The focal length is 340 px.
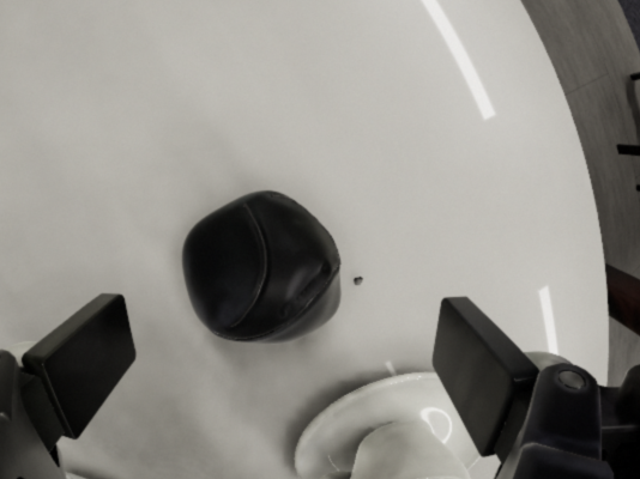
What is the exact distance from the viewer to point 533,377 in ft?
0.160

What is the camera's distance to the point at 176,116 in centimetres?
13.2

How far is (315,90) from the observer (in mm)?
133

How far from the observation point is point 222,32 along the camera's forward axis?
12.4 centimetres

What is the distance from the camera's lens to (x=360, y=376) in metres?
0.168

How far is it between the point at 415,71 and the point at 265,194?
0.086 m

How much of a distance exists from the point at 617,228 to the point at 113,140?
1681 mm

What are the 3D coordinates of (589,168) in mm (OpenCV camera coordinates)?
(1042, -277, 1010)

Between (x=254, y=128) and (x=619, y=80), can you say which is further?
(x=619, y=80)

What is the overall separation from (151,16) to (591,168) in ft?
4.766

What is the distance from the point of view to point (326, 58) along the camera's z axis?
12.9 cm

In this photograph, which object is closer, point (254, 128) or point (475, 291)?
point (254, 128)

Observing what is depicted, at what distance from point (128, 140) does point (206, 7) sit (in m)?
0.070

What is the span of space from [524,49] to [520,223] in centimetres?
8.9

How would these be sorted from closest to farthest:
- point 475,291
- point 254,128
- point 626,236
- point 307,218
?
point 307,218 → point 254,128 → point 475,291 → point 626,236

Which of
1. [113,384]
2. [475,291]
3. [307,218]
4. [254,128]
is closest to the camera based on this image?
[113,384]

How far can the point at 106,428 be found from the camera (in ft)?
0.571

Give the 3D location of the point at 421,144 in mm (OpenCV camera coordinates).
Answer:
(44, -42, 140)

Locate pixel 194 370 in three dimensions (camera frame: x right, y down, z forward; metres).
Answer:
(-0.066, 0.070, 0.163)

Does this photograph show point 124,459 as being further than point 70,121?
Yes

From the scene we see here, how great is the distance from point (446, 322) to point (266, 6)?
140 mm

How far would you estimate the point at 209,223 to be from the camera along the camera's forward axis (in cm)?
11.0

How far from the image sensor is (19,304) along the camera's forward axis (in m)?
0.149
